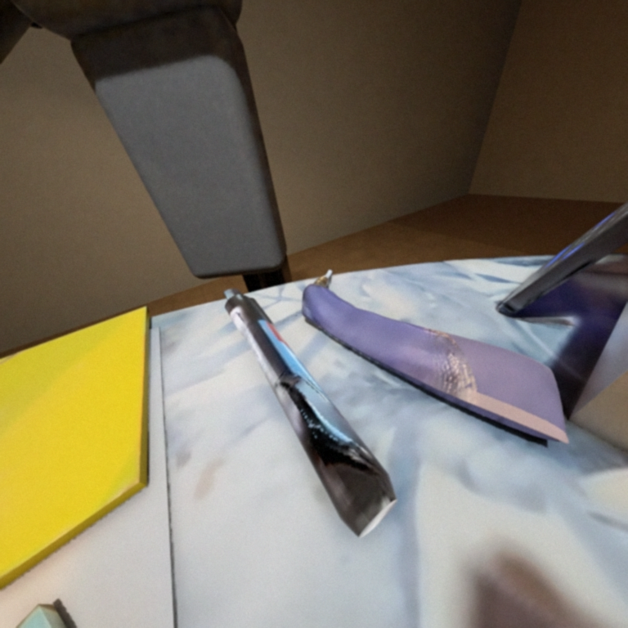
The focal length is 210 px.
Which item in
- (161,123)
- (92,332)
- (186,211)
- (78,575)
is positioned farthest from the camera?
(186,211)

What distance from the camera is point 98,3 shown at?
0.601 feet

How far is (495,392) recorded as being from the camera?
3.10 inches

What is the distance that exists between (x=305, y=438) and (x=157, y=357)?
0.120 meters

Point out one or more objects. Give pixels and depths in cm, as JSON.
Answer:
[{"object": "marker pen", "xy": [314, 428], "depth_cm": 7.2}, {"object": "white sheet", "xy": [137, 551], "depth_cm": 6.7}]

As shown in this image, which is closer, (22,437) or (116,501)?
(116,501)

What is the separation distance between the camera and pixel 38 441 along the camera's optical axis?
0.096 meters

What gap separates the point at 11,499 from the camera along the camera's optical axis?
0.258 feet

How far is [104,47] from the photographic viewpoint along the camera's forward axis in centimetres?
20.9

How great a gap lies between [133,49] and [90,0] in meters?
0.032

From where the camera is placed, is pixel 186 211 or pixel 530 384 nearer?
pixel 530 384

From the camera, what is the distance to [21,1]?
0.588 ft

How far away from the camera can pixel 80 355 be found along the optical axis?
142mm

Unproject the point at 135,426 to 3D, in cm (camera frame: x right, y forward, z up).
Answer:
(-8.1, 9.5, -5.1)

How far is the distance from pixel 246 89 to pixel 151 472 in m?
0.370

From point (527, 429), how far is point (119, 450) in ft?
0.518

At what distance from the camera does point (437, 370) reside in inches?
3.57

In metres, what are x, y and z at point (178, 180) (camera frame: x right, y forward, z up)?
(-0.179, 0.277, 0.177)
